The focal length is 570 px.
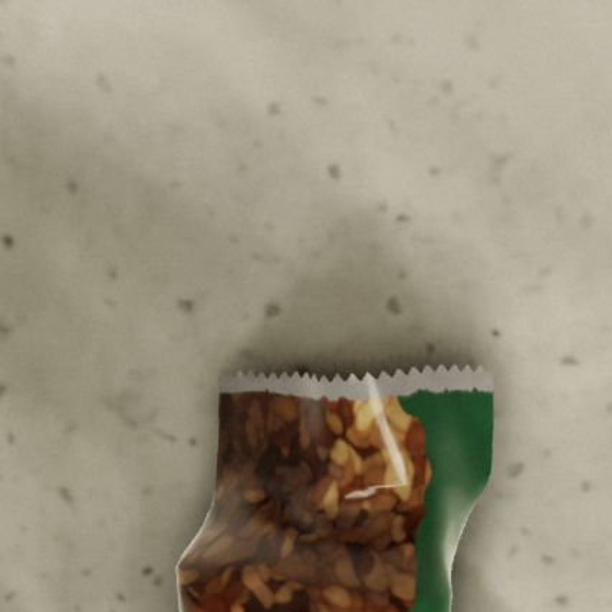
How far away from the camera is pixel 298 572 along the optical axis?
7.7cm

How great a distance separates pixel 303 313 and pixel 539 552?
58mm

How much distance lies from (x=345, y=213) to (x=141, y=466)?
0.06 m

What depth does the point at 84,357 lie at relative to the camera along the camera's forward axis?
10.0cm

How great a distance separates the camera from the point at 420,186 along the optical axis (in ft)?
0.32

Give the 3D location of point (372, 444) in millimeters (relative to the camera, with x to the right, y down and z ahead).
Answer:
(10, 20, 80)

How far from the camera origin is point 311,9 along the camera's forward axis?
0.10 meters

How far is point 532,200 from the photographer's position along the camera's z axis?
9.5 centimetres

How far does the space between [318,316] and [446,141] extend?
0.04 m

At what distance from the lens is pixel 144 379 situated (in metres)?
0.10

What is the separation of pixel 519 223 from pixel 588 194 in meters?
0.01

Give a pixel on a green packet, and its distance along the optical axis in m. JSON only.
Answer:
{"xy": [352, 502], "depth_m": 0.081}

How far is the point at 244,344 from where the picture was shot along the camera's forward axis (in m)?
0.10

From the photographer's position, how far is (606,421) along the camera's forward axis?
94 millimetres

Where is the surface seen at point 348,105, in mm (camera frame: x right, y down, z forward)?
(8, -33, 97)
